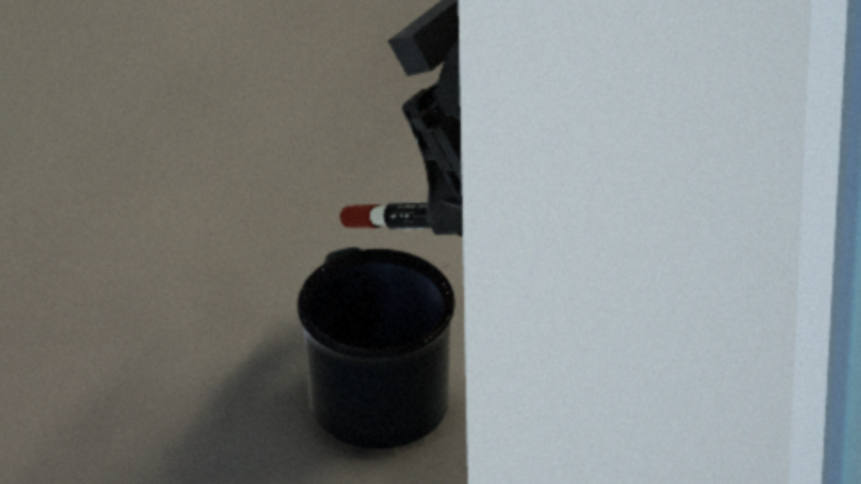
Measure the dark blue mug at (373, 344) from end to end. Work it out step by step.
Physical size ≈ 13.3 cm
Opposite edges: (368, 448), (378, 249)
Apparent size = √((378 − 368)² + (448 − 249)²) = 199 px
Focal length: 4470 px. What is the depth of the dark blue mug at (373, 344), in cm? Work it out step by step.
Distance = focal length × physical size ÷ apparent size = 4470 × 13.3 ÷ 199 = 298.7 cm
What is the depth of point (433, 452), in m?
2.971
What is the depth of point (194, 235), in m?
3.143
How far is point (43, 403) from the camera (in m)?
3.022
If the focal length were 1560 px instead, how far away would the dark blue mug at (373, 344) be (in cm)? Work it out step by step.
Distance = focal length × physical size ÷ apparent size = 1560 × 13.3 ÷ 199 = 104.3 cm
